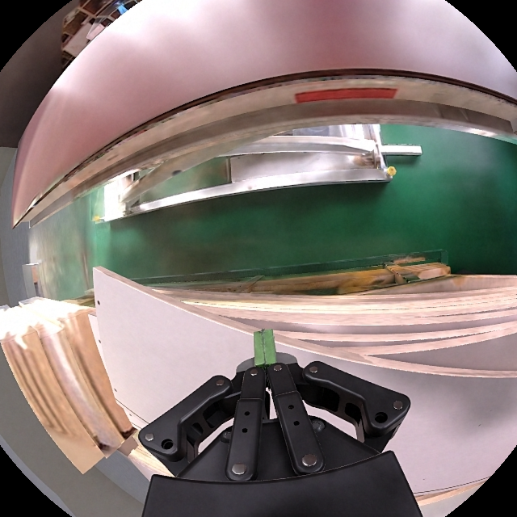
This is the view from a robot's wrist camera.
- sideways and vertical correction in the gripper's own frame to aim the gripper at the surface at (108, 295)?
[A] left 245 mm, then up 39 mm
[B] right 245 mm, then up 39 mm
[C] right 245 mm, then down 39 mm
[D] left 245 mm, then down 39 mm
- [D]
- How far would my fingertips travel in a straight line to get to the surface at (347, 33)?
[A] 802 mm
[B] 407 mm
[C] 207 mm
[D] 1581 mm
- [B]
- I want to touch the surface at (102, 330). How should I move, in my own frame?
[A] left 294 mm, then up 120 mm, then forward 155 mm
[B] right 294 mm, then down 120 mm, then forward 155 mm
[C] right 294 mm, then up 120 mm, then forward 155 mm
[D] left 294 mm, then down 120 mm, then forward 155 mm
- [D]
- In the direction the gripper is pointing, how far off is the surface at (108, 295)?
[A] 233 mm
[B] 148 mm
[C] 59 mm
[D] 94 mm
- [B]
